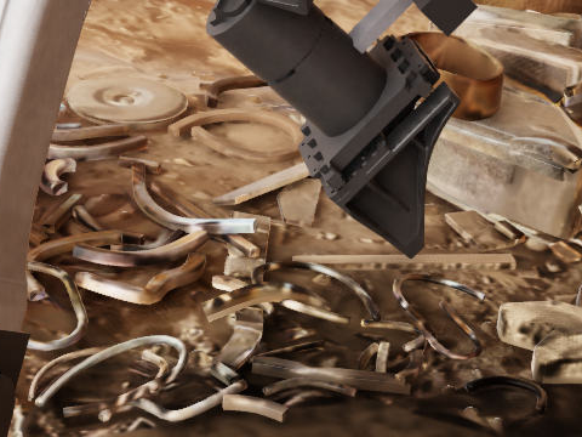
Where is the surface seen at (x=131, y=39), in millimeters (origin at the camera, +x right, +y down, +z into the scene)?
(-144, -161, 1488)

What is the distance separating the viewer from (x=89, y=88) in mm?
1311

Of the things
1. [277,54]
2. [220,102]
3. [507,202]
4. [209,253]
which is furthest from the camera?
[220,102]

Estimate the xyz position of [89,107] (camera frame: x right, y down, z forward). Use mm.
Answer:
(-156, -86, 1276)

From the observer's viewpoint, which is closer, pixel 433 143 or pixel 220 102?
pixel 433 143

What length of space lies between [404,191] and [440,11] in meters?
0.130

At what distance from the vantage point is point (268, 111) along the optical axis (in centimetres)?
130.7

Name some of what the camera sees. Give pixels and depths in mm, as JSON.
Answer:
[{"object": "round beige disc", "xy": [133, 91], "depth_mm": 1316}, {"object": "flat brown strip", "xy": [480, 262], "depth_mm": 1097}, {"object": "pale beige scrap", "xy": [538, 327], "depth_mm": 1003}]

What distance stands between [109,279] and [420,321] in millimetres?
192

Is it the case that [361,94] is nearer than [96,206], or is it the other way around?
[361,94]

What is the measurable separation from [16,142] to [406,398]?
1.147ft

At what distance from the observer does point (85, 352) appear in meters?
0.957

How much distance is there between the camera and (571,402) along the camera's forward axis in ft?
3.146

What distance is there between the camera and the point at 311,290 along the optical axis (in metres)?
1.052

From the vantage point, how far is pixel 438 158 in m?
1.196

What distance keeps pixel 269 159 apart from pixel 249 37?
0.795 ft

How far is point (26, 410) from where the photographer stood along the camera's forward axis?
90.7 cm

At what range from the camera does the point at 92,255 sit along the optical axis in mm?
1052
